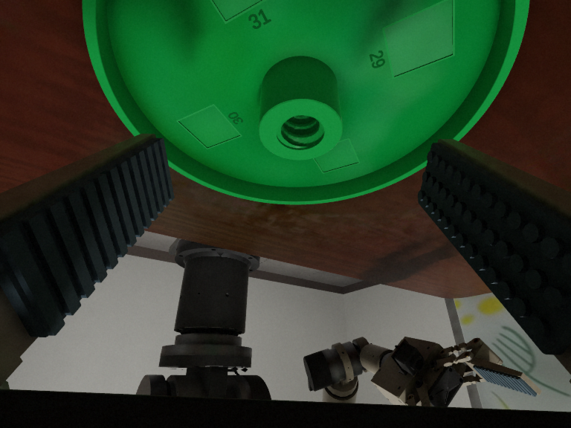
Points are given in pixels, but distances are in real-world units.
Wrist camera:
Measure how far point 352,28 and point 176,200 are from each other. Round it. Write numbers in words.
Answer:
twenty-two centimetres
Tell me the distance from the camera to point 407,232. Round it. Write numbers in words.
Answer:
thirty-five centimetres
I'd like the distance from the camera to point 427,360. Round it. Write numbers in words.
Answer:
thirty-five centimetres
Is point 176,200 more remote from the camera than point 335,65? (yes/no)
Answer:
yes
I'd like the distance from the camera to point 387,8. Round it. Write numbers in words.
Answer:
thirteen centimetres
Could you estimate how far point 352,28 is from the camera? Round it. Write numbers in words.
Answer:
fourteen centimetres
